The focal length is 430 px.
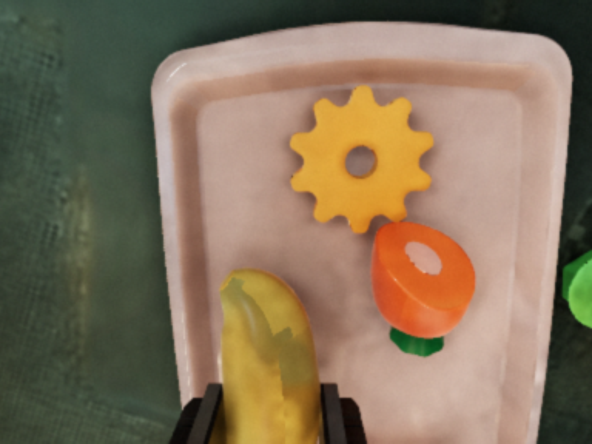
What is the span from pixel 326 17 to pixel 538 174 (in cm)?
9.9

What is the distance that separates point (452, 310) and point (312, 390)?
5.4cm

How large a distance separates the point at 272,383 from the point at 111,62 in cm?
13.1

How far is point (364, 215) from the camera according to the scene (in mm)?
163

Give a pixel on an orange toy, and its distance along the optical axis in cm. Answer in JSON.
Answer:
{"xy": [438, 289], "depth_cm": 14.3}

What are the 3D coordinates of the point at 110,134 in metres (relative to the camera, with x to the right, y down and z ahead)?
(-0.073, -0.034, 0.171)

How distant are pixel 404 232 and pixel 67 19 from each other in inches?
5.85

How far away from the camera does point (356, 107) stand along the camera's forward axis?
0.503ft

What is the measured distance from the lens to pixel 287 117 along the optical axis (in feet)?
0.54

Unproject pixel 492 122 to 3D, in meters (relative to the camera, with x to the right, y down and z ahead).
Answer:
(0.074, -0.038, 0.162)

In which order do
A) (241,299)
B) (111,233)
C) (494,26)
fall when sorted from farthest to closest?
1. (111,233)
2. (494,26)
3. (241,299)

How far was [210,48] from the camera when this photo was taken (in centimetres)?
15.0

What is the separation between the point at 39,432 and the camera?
0.670ft

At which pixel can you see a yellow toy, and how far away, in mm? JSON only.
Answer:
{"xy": [276, 363], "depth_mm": 137}

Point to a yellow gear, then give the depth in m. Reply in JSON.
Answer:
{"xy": [344, 124], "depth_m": 0.155}

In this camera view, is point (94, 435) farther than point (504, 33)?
Yes

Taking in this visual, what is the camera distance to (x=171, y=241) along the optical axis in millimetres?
165

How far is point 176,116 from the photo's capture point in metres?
0.16

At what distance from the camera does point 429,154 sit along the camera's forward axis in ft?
0.54

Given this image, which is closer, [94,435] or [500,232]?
[500,232]
